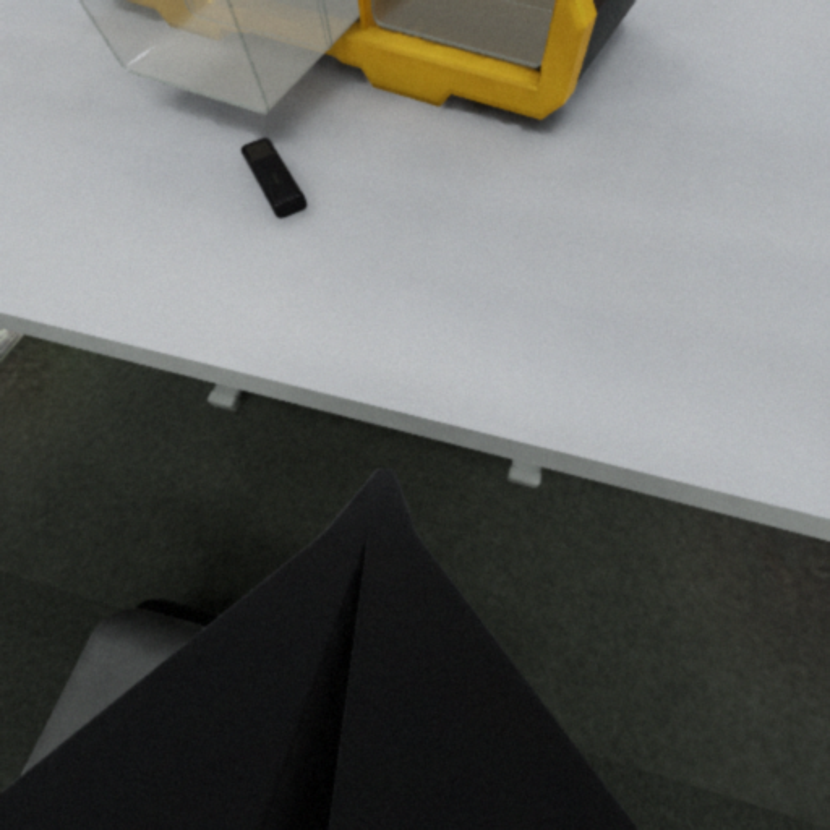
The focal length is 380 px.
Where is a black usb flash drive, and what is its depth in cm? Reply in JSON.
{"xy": [290, 203], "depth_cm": 19.8}
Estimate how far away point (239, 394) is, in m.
0.88
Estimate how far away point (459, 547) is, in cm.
74.5
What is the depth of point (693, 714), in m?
0.62
